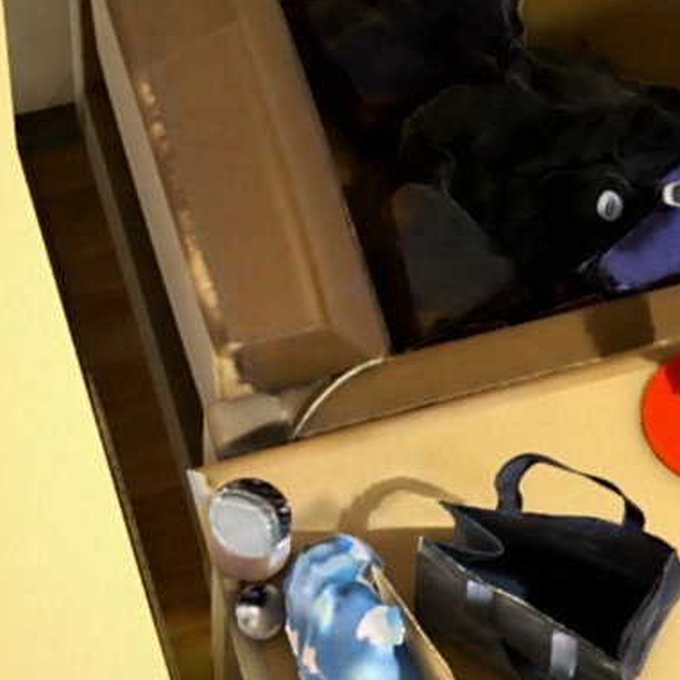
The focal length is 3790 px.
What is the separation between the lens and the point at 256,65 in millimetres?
4186

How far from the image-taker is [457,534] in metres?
3.933

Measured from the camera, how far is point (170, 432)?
4.705 meters

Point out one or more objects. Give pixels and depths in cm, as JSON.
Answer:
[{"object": "dark tote bag", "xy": [600, 625], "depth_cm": 398.9}, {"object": "dark cloth", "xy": [362, 47], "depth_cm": 448.3}]

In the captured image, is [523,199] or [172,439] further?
[172,439]

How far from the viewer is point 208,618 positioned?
15.737ft

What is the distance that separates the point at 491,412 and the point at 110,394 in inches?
37.29

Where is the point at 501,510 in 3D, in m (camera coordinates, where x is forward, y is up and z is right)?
(3.772, -0.170, 0.161)

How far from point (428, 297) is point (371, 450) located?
0.341 metres

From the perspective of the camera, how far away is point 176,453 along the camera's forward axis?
4.705m

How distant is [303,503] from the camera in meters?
4.033

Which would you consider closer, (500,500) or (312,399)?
(500,500)

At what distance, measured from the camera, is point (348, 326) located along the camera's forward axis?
4.125m

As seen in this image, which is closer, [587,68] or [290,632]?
[290,632]

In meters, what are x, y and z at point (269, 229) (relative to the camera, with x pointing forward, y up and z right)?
(4.079, 0.119, -0.076)

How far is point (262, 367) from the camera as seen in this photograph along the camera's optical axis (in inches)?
161.23

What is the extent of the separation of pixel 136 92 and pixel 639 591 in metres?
0.774

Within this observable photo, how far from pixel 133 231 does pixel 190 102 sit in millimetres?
542
